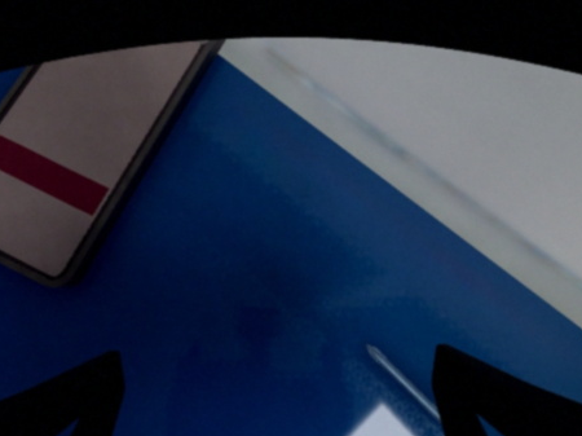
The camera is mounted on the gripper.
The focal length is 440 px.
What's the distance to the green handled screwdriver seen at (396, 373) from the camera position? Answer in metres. roughly 0.199 meters
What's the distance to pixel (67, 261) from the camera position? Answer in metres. roughly 0.198 meters
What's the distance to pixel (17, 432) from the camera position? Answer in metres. roughly 0.078 meters
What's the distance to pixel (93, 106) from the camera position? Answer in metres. roughly 0.217 meters
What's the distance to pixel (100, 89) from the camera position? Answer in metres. roughly 0.219 meters
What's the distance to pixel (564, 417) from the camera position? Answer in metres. roughly 0.072 meters
